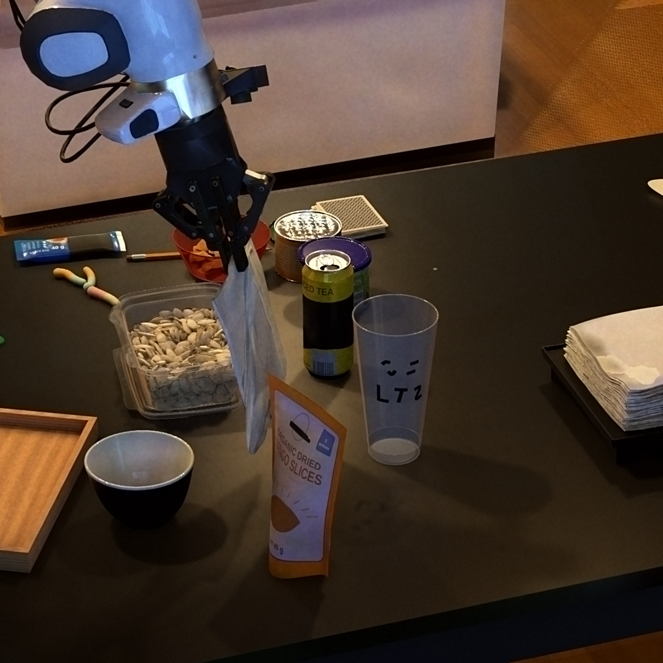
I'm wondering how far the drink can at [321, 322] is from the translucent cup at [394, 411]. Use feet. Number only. 0.7
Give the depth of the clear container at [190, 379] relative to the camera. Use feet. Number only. 9.3
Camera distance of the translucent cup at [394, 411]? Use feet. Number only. 9.0
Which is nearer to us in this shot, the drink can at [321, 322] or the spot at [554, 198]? drink can at [321, 322]
